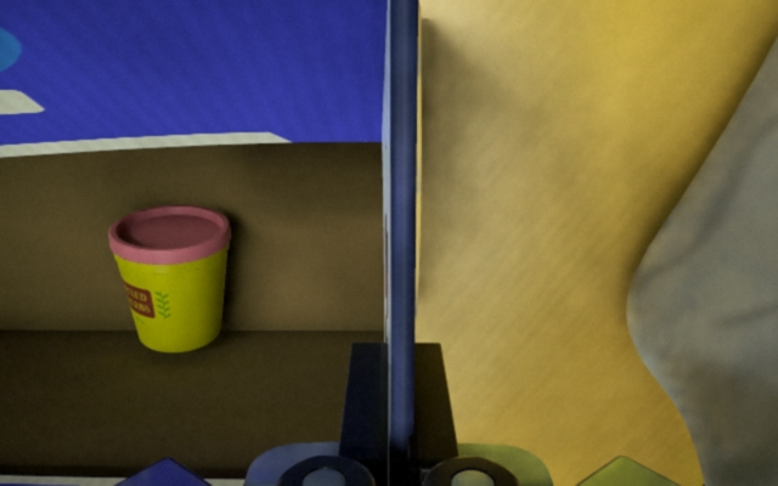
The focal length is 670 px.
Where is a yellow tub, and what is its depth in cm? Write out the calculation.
Location: (193, 292)
Opposite edges: (129, 304), (223, 296)
Size in the image = √((223 - 129)² + (304 - 296)²) = 94 px
Physical size ≈ 4.1 cm
Distance = focal length · physical size / size in the image = 670 · 4.1 / 94 = 29.2 cm
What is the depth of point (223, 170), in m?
0.32
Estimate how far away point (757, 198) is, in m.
0.25
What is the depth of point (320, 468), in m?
0.08
